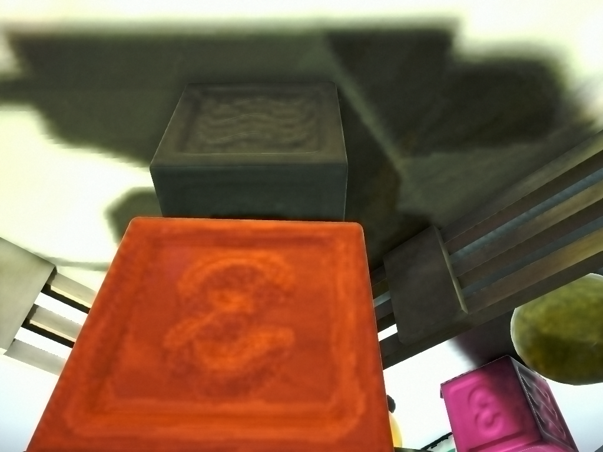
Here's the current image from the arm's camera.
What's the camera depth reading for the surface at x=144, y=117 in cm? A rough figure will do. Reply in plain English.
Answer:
The surface at x=144, y=117 sits 17 cm from the camera.
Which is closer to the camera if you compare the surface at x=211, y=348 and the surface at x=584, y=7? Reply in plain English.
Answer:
Of the surface at x=584, y=7 and the surface at x=211, y=348, the one nearer the lens is the surface at x=211, y=348.
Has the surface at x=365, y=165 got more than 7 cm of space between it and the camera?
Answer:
yes
